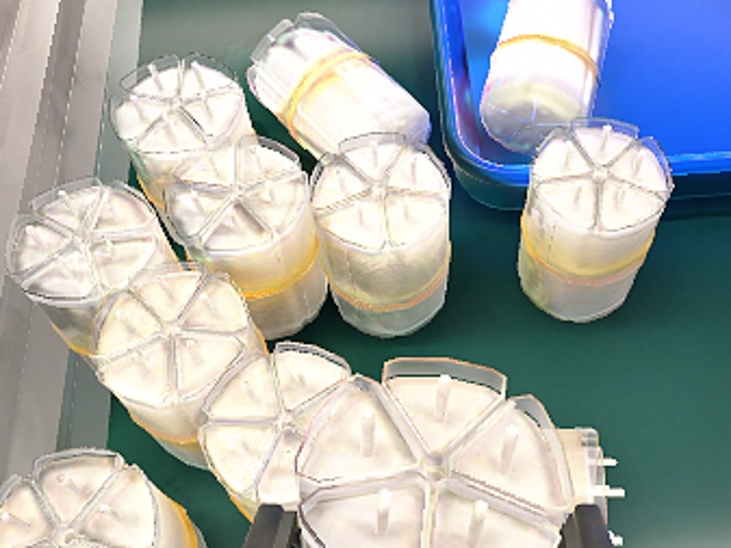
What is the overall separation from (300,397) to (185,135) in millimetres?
92

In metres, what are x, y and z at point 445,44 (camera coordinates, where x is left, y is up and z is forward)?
(-0.029, 0.083, 0.295)

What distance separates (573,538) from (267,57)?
213 millimetres

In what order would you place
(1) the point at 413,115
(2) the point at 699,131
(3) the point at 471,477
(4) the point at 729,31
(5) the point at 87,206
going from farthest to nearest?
(4) the point at 729,31, (2) the point at 699,131, (1) the point at 413,115, (5) the point at 87,206, (3) the point at 471,477

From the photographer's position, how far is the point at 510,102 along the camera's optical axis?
0.28 m

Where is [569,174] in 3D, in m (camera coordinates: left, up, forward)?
(-0.057, 0.028, 0.228)

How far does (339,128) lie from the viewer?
27.3 centimetres

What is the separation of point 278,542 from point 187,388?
8.9 centimetres

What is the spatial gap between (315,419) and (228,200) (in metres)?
0.12

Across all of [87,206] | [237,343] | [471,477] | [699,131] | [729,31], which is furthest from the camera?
[729,31]

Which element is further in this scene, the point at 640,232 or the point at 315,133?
the point at 315,133

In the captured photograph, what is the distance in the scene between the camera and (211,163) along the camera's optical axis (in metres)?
0.24

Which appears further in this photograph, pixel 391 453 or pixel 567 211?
pixel 567 211

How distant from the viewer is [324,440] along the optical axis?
0.417 ft

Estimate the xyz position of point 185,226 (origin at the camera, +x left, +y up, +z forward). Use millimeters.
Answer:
(49, 13, 234)

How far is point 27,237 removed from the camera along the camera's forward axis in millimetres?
236

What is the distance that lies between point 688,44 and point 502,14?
77 millimetres

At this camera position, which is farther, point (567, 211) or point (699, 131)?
point (699, 131)

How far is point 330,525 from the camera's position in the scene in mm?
118

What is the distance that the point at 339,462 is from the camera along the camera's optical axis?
0.409ft

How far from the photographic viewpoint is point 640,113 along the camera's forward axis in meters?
0.31

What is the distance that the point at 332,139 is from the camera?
27.5cm
